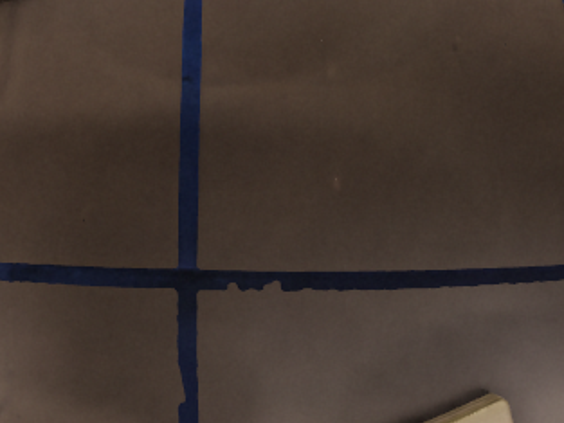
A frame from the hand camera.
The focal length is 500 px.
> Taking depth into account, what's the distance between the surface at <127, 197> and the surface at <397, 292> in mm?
146
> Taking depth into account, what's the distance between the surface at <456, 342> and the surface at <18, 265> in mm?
236
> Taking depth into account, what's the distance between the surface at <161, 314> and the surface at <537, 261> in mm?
206
